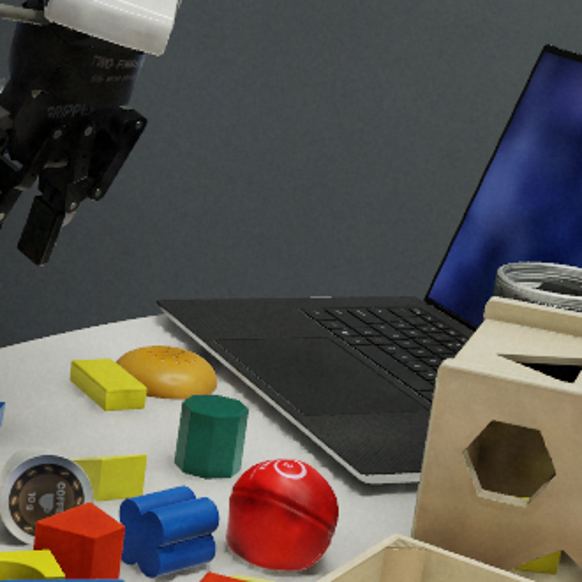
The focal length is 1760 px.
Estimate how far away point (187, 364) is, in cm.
118.3
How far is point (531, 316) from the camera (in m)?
0.94
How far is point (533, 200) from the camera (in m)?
1.33
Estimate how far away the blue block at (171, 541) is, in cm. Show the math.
Physical span ≈ 4.4 cm
Endpoints: (158, 490), (179, 571)
Apparent span = √((179 - 158)² + (571 - 490)²) = 84 px
Distance from the camera = focal length × physical span / apparent span = 1760 × 4.4 / 84 = 92.2 cm
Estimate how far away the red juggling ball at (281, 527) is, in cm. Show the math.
Physical span ≈ 5.9 cm
Endpoints: (277, 569), (289, 458)
Apparent span = √((289 - 277)² + (569 - 458)²) = 112 px
Distance from the camera = focal length × physical span / apparent span = 1760 × 5.9 / 112 = 92.7 cm
